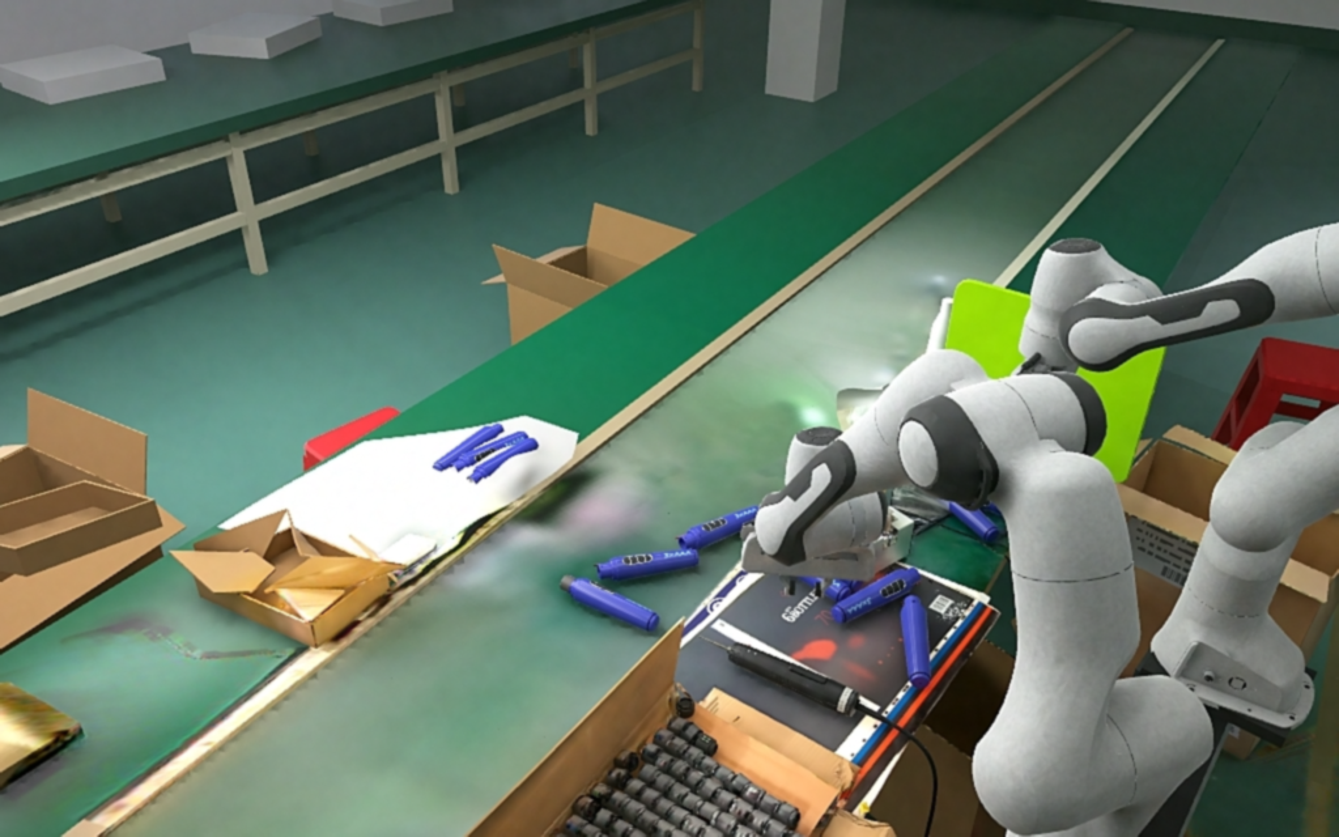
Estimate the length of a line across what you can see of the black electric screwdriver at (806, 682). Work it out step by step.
Actual span ≈ 20.8 cm
Edge pixels: (728, 646), (855, 705)
Apparent span = sqrt((855 - 728)^2 + (705 - 646)^2) = 140 px
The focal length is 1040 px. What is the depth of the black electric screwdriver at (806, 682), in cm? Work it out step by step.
Depth = focal length * actual span / apparent span = 1040 * 20.8 / 140 = 154.5 cm
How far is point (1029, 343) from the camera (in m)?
1.536
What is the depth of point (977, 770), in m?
1.005
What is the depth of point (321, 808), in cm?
138.3
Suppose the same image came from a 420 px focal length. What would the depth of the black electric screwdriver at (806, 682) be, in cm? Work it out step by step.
Depth = focal length * actual span / apparent span = 420 * 20.8 / 140 = 62.4 cm
